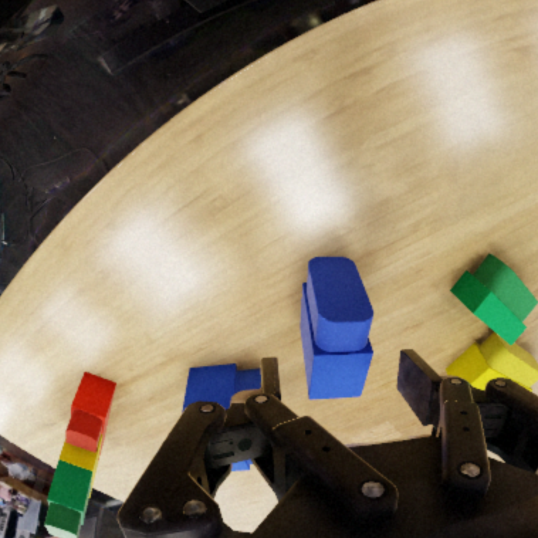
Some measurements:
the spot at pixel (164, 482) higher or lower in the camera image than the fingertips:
lower
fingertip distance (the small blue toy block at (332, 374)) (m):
0.012
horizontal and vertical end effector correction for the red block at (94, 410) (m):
0.181 left, 0.072 down
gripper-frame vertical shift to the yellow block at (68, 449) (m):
0.104 down
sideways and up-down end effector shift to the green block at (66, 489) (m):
0.201 left, 0.121 down
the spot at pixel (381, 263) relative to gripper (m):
0.037 right, 0.046 up, 0.056 forward
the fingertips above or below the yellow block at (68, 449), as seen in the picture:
above
